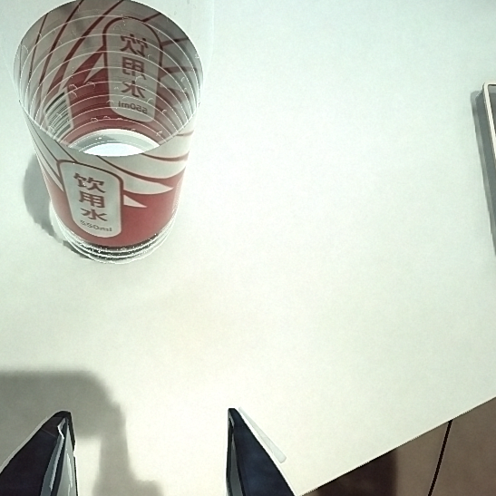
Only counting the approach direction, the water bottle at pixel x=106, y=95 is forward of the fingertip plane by 80 mm.
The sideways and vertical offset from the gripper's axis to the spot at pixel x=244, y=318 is 33 mm to the right and 101 mm down.
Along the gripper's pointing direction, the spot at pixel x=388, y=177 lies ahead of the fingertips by 245 mm.
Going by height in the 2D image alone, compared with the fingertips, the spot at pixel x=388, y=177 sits higher.
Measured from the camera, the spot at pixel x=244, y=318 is 305 mm away.
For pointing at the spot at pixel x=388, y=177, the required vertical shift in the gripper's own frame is down.
